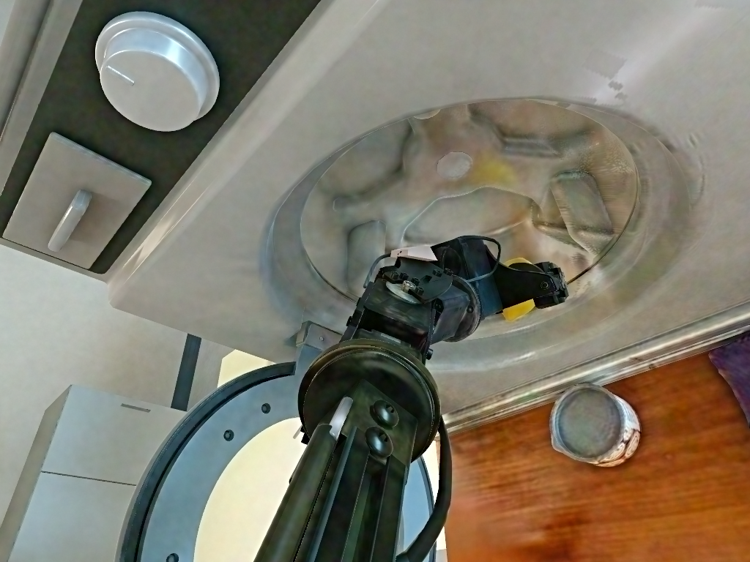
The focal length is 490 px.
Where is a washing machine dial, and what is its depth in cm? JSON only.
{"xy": [144, 72], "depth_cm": 19.8}
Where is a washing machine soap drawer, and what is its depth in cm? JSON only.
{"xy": [94, 200], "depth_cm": 27.5}
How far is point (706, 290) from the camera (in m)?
0.34
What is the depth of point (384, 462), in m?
0.13
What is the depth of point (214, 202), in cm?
26.4
